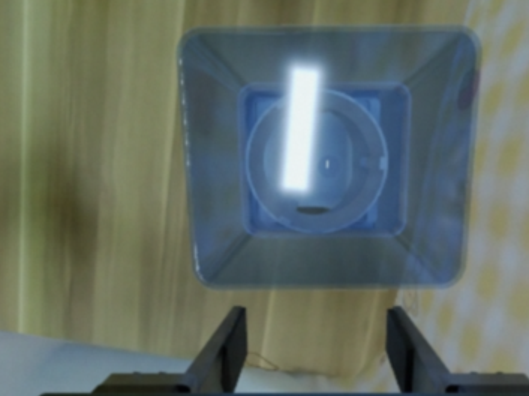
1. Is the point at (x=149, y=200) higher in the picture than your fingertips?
yes
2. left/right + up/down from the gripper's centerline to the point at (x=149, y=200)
left: 201 millimeters, then up: 34 millimeters
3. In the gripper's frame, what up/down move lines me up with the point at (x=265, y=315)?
down: 113 millimeters
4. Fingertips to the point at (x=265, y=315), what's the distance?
305 millimeters
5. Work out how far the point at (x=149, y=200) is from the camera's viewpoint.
451 millimeters
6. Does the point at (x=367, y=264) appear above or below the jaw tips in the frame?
above
